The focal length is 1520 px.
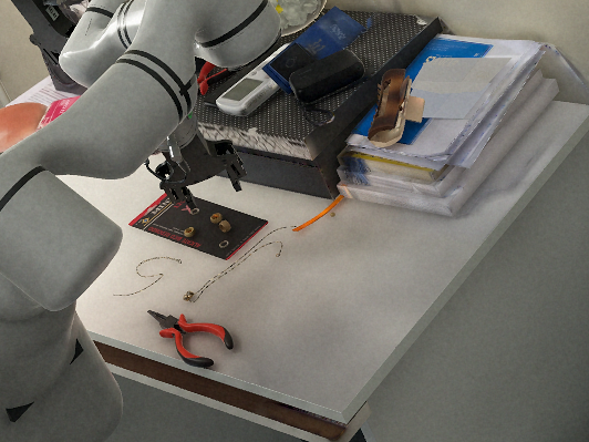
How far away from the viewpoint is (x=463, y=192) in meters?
1.684

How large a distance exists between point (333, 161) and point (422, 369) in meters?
0.303

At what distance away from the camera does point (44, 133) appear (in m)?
1.129

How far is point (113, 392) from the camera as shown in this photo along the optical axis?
1382mm

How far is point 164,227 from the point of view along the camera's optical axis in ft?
6.120

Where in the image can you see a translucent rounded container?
[301,0]

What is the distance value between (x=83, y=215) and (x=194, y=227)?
2.442ft

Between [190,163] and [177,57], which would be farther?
[190,163]

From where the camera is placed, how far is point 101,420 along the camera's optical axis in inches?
53.93

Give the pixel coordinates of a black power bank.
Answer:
(328, 71)

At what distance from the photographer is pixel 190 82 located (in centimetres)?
121.3

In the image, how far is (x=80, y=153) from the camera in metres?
1.140

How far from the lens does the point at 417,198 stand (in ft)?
5.562

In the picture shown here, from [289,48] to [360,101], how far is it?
129 millimetres

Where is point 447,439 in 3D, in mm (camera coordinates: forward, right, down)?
(1642, 165, 235)

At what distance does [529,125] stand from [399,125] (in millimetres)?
159

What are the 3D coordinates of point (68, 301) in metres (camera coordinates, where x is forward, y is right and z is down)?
(1.101, -0.163, 0.058)

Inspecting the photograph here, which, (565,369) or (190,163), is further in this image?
(565,369)

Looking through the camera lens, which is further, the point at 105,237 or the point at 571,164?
the point at 571,164
